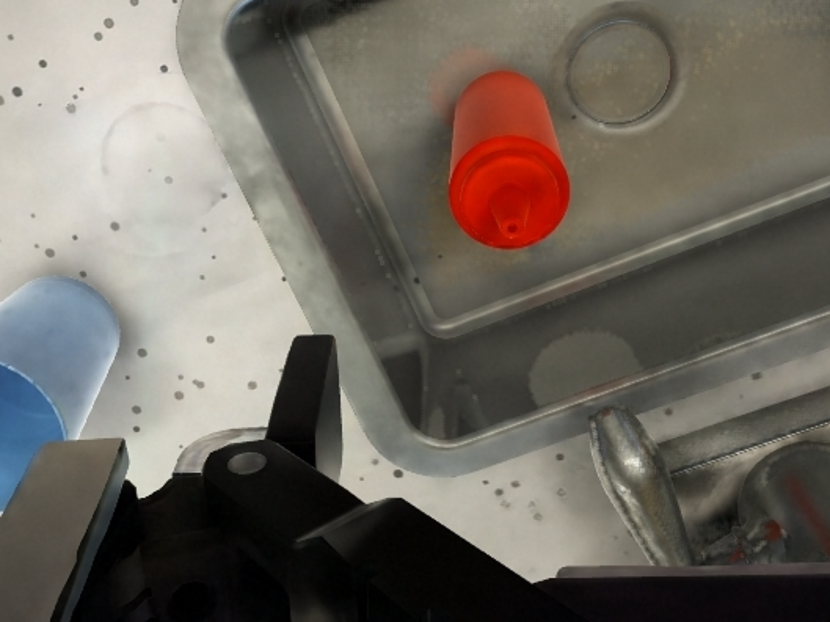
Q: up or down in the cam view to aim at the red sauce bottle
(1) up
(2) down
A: 1
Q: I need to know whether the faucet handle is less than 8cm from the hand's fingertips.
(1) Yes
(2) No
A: 2
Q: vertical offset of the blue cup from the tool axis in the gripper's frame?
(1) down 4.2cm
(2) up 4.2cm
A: 1
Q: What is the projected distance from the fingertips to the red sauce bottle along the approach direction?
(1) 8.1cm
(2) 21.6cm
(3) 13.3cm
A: 3
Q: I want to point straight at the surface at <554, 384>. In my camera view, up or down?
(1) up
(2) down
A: 2
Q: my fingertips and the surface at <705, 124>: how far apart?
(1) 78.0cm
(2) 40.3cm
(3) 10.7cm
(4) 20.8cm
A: 4
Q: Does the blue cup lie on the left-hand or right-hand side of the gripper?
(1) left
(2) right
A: 1
